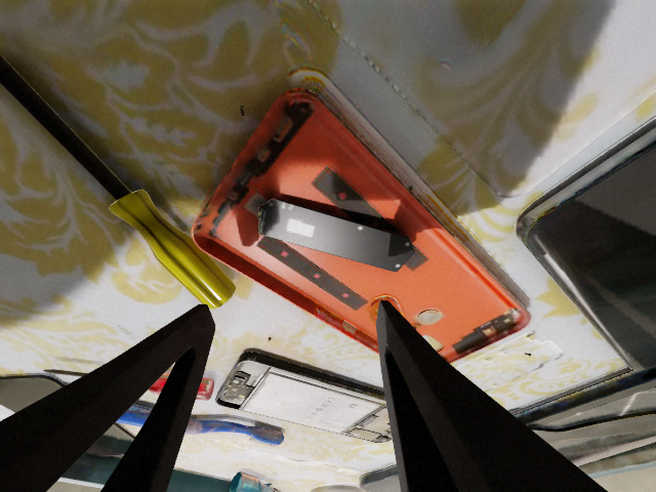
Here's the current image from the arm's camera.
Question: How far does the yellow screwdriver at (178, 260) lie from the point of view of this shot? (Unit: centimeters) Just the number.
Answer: 10.1

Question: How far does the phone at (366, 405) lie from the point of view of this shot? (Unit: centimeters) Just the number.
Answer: 18.6

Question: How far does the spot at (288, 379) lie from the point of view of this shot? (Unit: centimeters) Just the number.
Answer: 16.6

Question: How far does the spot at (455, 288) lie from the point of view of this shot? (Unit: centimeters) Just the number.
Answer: 12.7

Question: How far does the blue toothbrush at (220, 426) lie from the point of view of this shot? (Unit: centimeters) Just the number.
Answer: 21.1

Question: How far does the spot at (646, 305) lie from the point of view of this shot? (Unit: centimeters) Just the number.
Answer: 12.3

